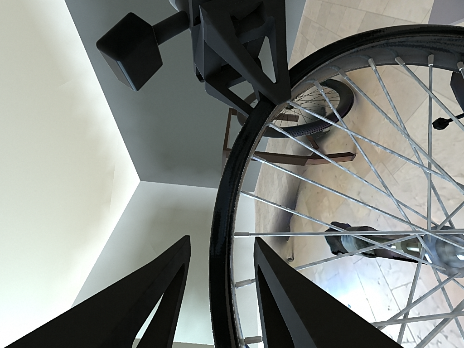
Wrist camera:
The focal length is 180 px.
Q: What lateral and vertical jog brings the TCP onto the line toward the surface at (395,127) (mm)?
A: right: 144 mm and up: 60 mm
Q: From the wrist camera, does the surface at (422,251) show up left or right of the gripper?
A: right
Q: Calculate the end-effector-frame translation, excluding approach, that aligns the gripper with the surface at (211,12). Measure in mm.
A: left: 8 mm and up: 138 mm
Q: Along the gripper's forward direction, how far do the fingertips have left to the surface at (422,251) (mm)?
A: 41 mm
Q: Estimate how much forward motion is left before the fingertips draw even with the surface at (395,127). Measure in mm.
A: 70 mm
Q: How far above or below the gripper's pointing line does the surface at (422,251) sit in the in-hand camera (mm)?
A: down: 45 mm
